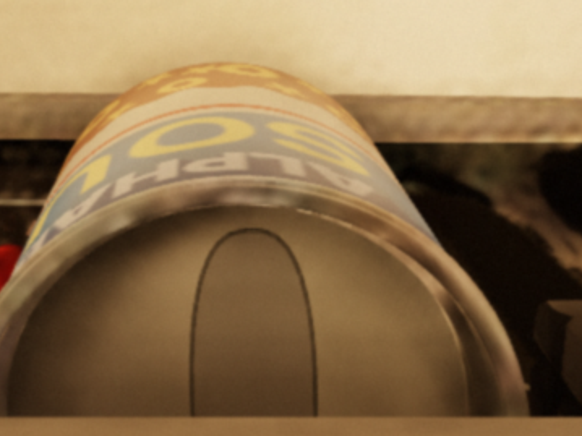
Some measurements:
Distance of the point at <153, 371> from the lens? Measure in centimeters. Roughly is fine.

roughly 13 centimeters

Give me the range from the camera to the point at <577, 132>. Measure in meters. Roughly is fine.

roughly 0.20 meters

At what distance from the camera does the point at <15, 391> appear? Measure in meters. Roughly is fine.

roughly 0.13 meters

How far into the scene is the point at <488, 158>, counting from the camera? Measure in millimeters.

roughly 196 millimeters

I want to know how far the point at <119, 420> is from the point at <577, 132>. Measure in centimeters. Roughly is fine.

roughly 13 centimeters

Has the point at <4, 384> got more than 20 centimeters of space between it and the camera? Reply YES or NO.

NO

